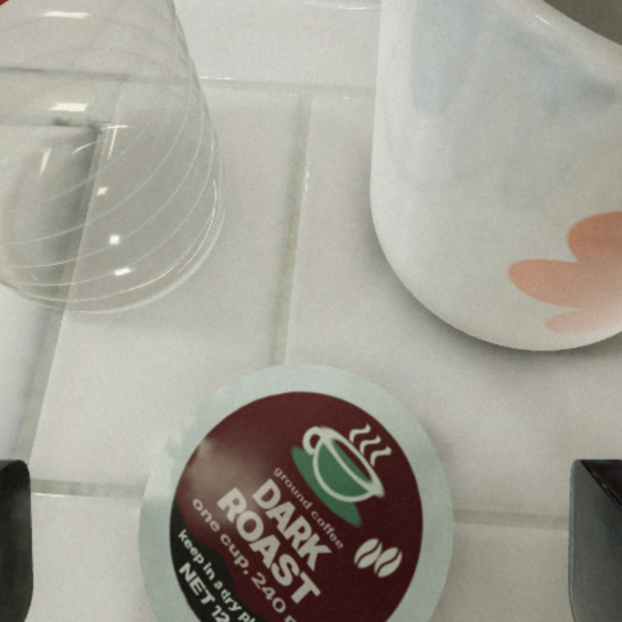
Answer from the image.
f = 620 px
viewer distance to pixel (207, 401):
4.2 inches
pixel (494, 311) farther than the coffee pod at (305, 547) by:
1.1 inches
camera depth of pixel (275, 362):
6.1 inches
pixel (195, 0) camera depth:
7.2 inches
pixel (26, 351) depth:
6.2 inches
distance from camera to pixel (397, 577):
3.8 inches
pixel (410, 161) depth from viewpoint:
4.1 inches
